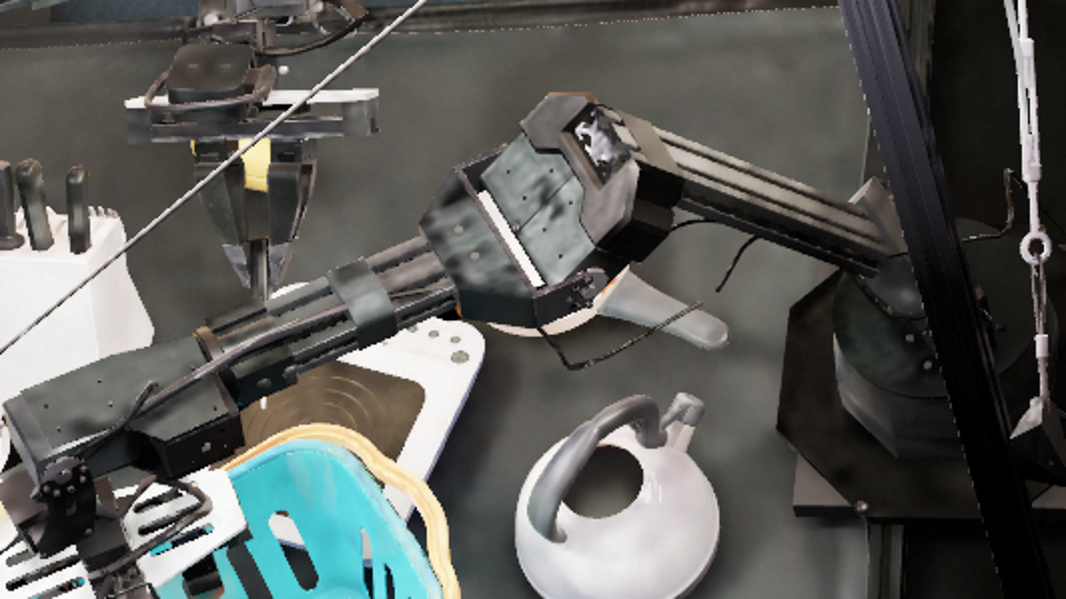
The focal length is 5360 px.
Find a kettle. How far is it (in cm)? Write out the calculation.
Pixel: (616, 523)
Edges: (515, 524), (714, 497)
Size in the image = √((714 − 515)² + (524 − 497)²) = 201 px
True size ≈ 12.1 cm
Depth = focal length × true size / size in the image = 5360 × 12.1 / 201 = 322.7 cm
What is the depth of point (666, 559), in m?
3.187
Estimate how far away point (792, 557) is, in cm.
321.6
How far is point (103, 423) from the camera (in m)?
2.844
